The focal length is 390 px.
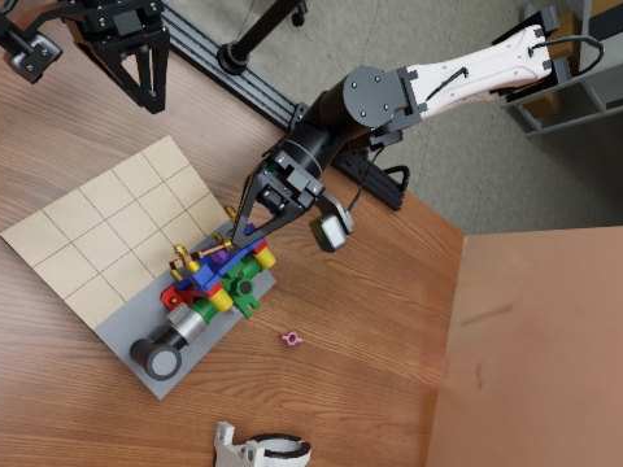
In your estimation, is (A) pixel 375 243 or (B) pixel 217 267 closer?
(B) pixel 217 267

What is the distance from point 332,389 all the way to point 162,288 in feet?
1.340

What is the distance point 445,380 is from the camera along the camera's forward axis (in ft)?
3.226

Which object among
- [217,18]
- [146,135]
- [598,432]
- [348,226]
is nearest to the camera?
[348,226]

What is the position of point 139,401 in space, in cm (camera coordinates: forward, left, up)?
(57.5, 25.1, -24.5)

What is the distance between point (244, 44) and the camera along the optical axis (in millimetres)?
635

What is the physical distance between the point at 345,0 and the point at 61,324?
2.026 meters

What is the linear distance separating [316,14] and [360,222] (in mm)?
1411

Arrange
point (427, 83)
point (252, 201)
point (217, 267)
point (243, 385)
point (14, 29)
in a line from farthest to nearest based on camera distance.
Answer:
1. point (243, 385)
2. point (217, 267)
3. point (427, 83)
4. point (252, 201)
5. point (14, 29)

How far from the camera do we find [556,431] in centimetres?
78.2

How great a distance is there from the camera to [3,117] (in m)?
0.511

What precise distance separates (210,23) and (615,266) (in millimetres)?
1528

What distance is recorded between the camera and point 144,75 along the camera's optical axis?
16.11 inches

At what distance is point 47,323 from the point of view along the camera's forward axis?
0.518 meters

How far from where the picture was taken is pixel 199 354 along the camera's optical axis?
599 millimetres

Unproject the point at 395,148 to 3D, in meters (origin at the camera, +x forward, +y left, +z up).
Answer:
(2.109, -0.452, 0.459)

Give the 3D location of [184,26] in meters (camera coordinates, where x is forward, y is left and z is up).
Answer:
(0.649, 0.209, 0.342)

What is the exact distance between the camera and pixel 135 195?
566 mm

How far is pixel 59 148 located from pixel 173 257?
0.701 feet

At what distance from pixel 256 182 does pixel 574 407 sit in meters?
0.800

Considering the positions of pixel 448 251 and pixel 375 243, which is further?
pixel 448 251

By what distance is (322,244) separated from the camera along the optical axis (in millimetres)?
448

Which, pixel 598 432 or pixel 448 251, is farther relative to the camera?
pixel 448 251
